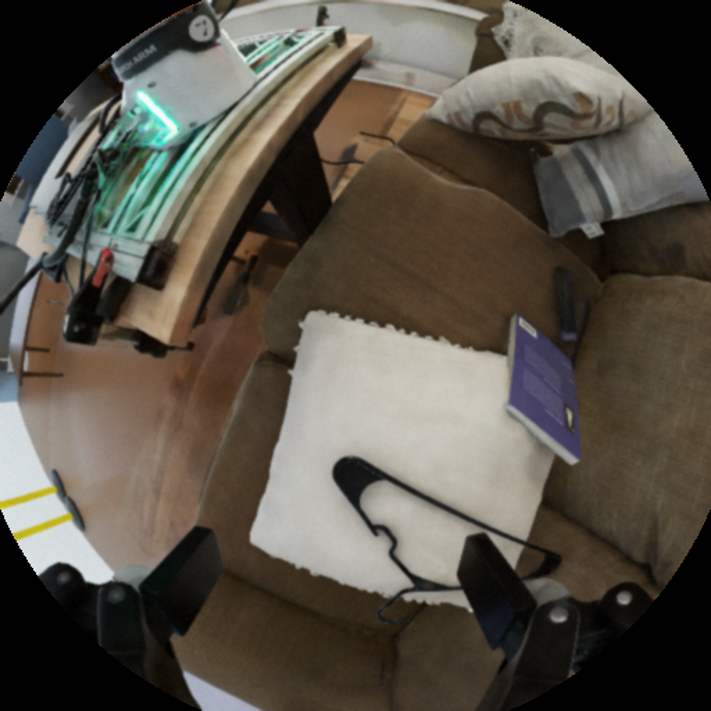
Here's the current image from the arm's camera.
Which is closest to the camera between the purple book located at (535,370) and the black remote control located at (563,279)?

the purple book

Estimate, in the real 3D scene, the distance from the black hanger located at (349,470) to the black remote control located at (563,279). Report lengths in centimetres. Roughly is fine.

51 centimetres

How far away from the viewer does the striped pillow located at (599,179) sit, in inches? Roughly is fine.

11 inches

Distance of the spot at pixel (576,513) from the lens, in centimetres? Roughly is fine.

29 centimetres

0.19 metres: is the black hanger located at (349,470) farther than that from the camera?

yes

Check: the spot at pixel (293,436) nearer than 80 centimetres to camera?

yes

